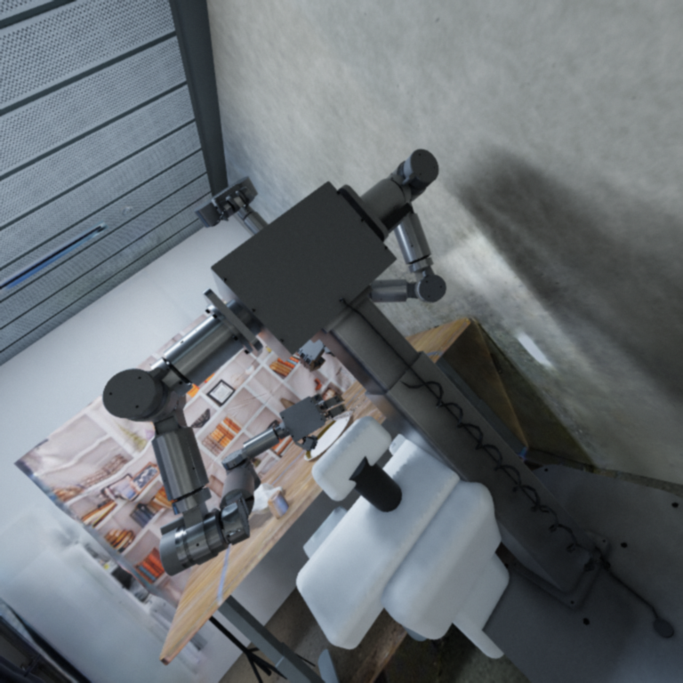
The Euclidean distance from the surface at 348,657 to the surface at 623,550 measures 1435 millimetres.
The surface at 348,657 is at a depth of 1498 millimetres.
The surface at 196,366 lies at roughly 593 millimetres from the camera.
The distance from the surface at 673,679 to the surface at 373,425 is 639 millimetres.
The distance between the lens and the surface at 623,550 is 708 millimetres.
The surface at 673,679 has a depth from the camera of 525 millimetres.
The surface at 373,425 has a depth from the camera of 638 millimetres.
In the depth comparison of the surface at 190,594 and the surface at 349,495, the closer one is the surface at 190,594.
